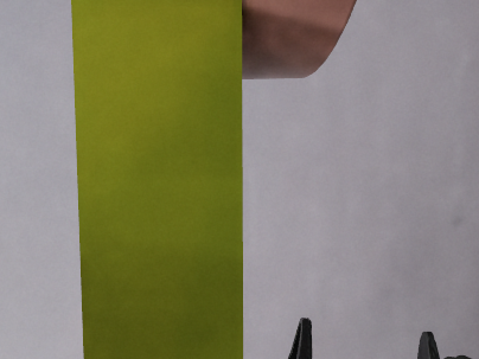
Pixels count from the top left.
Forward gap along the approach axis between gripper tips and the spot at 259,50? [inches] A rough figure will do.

About 1 inch, forward only.

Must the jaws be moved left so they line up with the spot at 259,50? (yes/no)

no

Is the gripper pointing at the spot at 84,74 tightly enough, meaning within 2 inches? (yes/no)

yes

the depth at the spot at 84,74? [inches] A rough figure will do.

About 5 inches from the camera.

